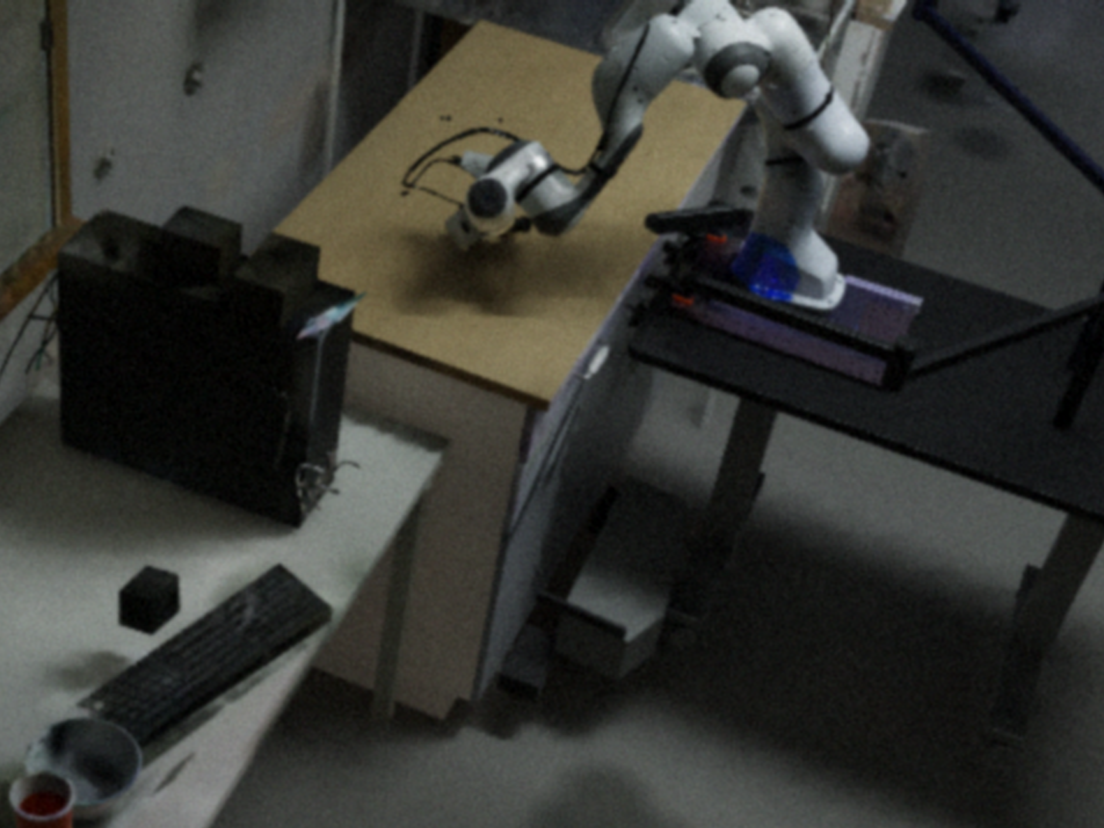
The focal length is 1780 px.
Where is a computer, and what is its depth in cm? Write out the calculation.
Pixel: (161, 383)
Edges: (58, 322), (340, 414)
Size in the image = sqrt((340 - 58)^2 + (414 - 322)^2) = 297 px
Actual size ≈ 48.9 cm
Distance from the camera = focal length * actual size / size in the image = 1780 * 48.9 / 297 = 293.1 cm
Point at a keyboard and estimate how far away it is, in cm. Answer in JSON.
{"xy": [284, 618], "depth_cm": 282.9}
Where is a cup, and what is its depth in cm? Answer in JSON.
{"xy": [54, 794], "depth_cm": 244.6}
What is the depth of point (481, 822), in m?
3.563
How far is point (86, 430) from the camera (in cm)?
306.8
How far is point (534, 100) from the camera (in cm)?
385.9
